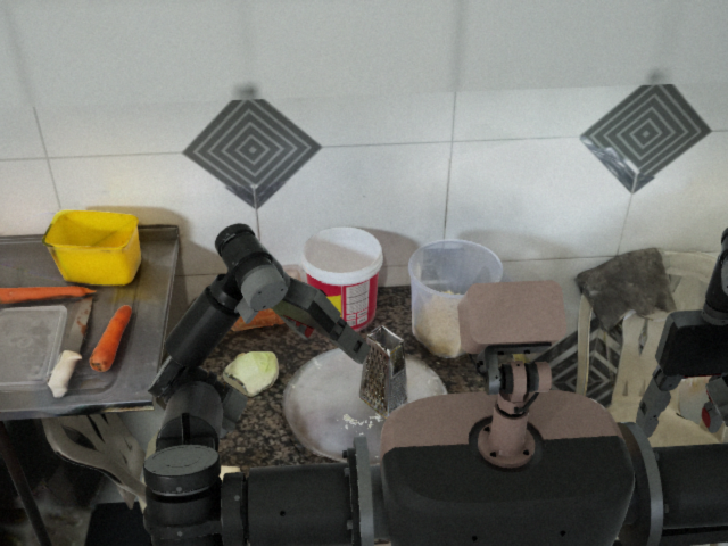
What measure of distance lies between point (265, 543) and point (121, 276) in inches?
36.90

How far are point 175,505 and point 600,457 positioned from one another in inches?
19.88

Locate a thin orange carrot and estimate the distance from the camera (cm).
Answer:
(50,294), 179.0 cm

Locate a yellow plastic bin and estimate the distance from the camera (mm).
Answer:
(97, 242), 1903 mm

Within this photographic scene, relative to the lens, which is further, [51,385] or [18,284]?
[18,284]

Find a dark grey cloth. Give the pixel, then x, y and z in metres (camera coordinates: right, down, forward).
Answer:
(627, 292), at (0.658, 0.050, 2.127)

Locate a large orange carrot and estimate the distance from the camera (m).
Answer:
(106, 345), 1.642 m

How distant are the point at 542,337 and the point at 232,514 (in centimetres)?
42.4

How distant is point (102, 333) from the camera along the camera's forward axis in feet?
5.640

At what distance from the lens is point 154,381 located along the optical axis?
128.7cm

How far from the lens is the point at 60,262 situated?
180.1 cm

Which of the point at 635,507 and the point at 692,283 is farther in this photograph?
the point at 692,283

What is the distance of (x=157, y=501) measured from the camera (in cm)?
101.6

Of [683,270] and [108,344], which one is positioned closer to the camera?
[108,344]

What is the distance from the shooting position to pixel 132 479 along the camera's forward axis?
1.867m

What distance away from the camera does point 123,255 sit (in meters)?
1.778

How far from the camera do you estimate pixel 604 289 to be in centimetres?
211.4

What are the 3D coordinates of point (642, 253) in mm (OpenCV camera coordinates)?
(686, -49, 2099)

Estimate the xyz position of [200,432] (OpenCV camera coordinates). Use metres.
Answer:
(-0.214, 0.209, 1.115)

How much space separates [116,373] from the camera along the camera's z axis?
162.8 cm

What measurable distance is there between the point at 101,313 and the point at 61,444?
0.281 metres
